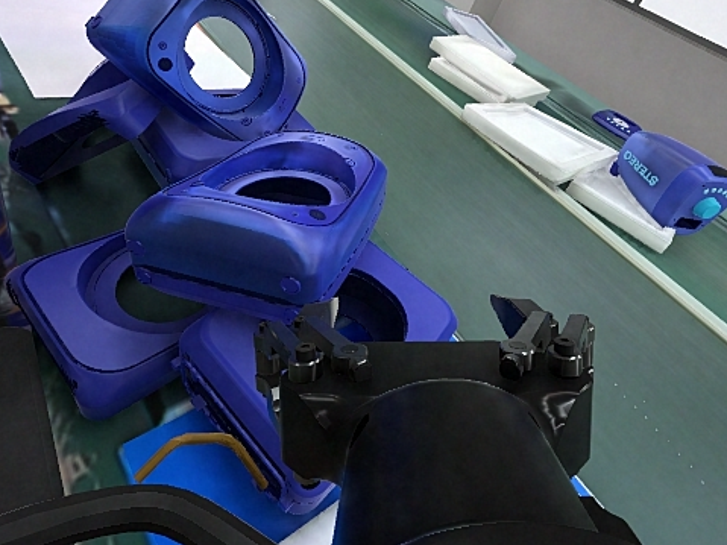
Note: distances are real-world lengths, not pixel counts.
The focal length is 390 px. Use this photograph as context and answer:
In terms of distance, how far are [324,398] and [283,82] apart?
50.7 centimetres

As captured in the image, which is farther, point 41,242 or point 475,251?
point 475,251

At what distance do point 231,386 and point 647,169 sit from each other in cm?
102.9

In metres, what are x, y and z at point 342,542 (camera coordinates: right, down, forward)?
(-0.002, 0.041, 0.070)

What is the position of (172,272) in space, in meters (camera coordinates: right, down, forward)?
(-0.147, -0.006, 0.327)

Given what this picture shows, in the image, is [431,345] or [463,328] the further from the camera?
[463,328]

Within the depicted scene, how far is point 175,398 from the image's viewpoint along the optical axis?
1.271 feet

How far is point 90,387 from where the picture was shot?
33.9 cm

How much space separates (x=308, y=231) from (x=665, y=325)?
727mm

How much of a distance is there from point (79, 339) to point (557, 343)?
1.196 feet

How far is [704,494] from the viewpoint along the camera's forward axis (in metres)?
0.497

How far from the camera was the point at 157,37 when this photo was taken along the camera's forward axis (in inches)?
14.88

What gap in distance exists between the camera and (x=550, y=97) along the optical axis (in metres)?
1.330

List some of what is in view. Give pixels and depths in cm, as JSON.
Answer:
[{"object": "blue plastic housing", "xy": [290, 252], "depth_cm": 28.4}, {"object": "white rectangular slab", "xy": [541, 143], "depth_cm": 92.8}]

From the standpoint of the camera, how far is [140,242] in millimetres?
313

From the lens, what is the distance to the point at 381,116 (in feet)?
2.899

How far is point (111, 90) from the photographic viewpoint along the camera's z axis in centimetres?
43.1

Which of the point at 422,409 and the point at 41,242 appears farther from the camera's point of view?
the point at 41,242
